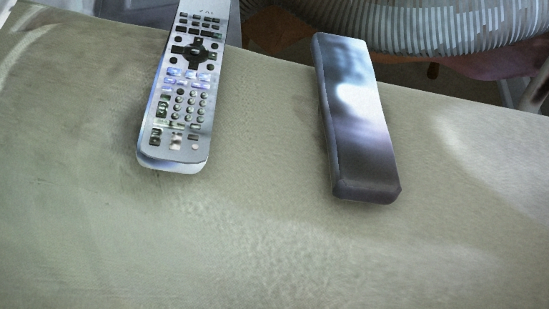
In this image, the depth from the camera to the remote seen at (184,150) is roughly 44.5cm.
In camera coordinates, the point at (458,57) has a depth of 119.6cm.
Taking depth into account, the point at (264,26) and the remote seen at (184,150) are 76.4cm apart.
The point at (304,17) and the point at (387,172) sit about 53.8cm from each other.
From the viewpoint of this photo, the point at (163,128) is 45.5cm away.
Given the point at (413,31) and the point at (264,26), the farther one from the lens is the point at (264,26).
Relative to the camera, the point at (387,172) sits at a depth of 47.0cm.
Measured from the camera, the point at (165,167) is 44.3cm away.
